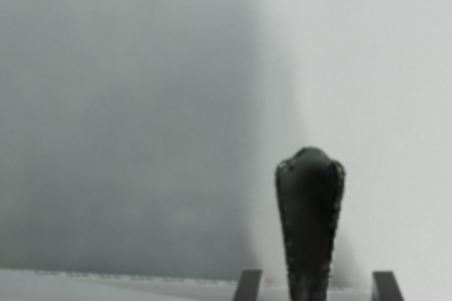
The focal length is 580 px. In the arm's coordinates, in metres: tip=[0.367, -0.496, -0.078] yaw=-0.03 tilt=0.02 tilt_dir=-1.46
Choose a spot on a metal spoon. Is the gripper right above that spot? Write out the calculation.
Metal spoon: pixel (308, 195)
Spot straight below the gripper: (317, 278)
Gap right in the image ≈ -0.004 m
Gap up in the image ≈ 0.032 m
Image right, in the arm's axes = (cos(yaw), sin(yaw)) = (cos(-0.03), sin(-0.03)) = (1.000, -0.030)
Image up, in the arm's axes = (-sin(yaw), cos(yaw)) = (0.030, 1.000)
Move = gap right * image right + gap up * image up = -0.004 * (1.000, -0.030) + 0.032 * (0.030, 1.000) = (-0.003, 0.032) m
Target = tip + move = (0.367, -0.496) + (-0.003, 0.032) = (0.364, -0.464) m
Length of the move = sqrt((-0.003)^2 + 0.032^2) = 0.032 m
Lined up (within 0.02 m)? 0.032 >= 0.02, so no
